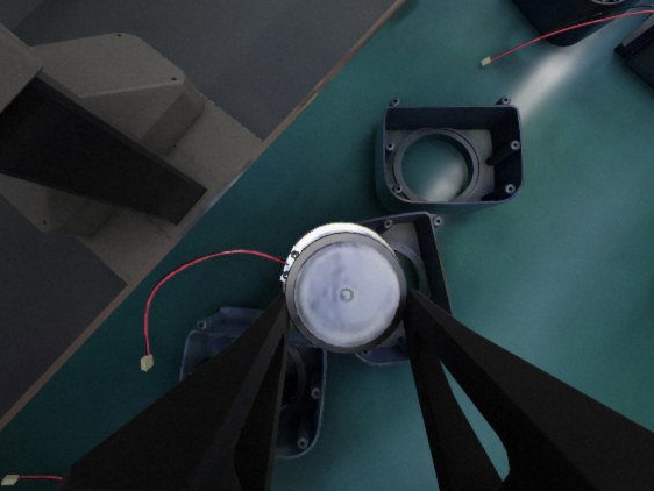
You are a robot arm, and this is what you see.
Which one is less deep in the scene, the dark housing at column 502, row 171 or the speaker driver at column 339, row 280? the speaker driver
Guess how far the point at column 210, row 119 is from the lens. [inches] 29.2 inches
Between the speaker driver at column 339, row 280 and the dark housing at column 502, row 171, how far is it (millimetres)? 144 millimetres
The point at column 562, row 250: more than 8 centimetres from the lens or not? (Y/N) Y
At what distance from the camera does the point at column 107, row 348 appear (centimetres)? 19.4 centimetres
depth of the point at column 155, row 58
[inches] 25.0 inches
